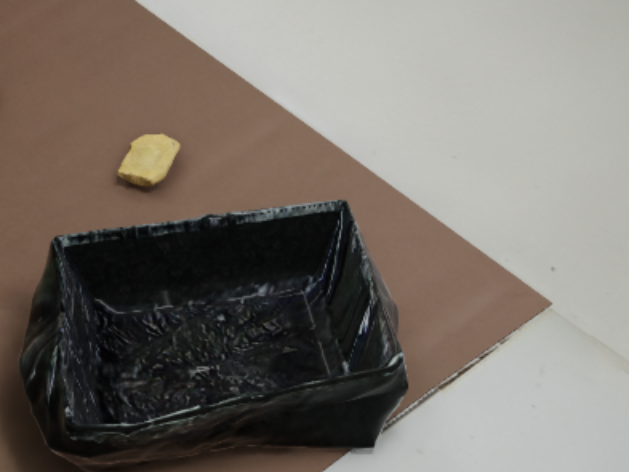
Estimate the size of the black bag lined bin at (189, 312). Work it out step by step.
Actual size ≈ 38.1 cm
Opposite edges: (17, 362), (398, 319)
Size in the image = √((398 − 17)² + (362 − 319)²) = 383 px
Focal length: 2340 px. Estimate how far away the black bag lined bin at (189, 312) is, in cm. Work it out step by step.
Depth = focal length × actual size ÷ size in the image = 2340 × 38.1 ÷ 383 = 232.8 cm
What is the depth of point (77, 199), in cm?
258.7
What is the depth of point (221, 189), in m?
2.59
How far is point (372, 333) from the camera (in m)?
2.34
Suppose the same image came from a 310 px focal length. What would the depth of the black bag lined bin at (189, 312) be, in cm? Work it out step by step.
Depth = focal length × actual size ÷ size in the image = 310 × 38.1 ÷ 383 = 30.8 cm
